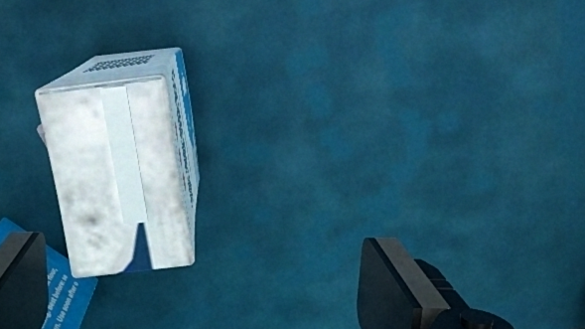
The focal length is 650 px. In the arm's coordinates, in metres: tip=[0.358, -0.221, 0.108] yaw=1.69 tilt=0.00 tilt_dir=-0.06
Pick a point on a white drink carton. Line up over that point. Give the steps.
White drink carton: at (125, 126)
Where the gripper would land: (205, 125)
Gap right in the image ≈ -0.025 m
Gap up in the image ≈ 0.022 m
Image right, in the arm's axes = (cos(yaw), sin(yaw)) = (cos(1.69), sin(1.69)) = (-0.119, 0.993)
Image up, in the arm's axes = (-sin(yaw), cos(yaw)) = (-0.993, -0.119)
Move = gap right * image right + gap up * image up = -0.025 * (-0.119, 0.993) + 0.022 * (-0.993, -0.119) = (-0.019, -0.027) m
Goal = tip + move = (0.358, -0.221) + (-0.019, -0.027) = (0.339, -0.248) m
Distance to move = sqrt((-0.019)^2 + (-0.027)^2) = 0.033 m
Lined up already (within 0.02 m)? 0.033 >= 0.02, so no
